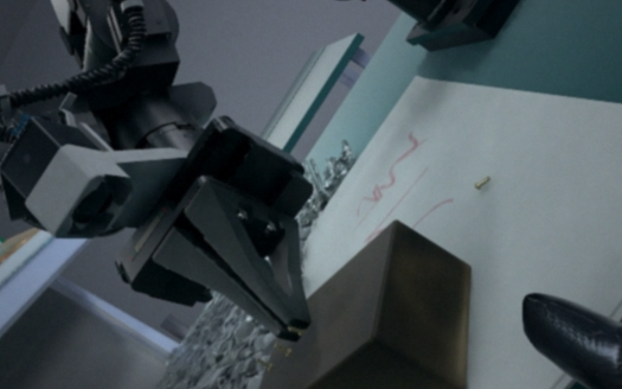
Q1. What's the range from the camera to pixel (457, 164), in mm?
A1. Roughly 386 mm.

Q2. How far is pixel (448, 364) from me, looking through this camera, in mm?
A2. Roughly 244 mm.

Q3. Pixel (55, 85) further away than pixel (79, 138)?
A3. Yes.

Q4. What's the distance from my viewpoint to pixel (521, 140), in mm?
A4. Roughly 323 mm.

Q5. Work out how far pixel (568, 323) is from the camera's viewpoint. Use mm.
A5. Roughly 168 mm.

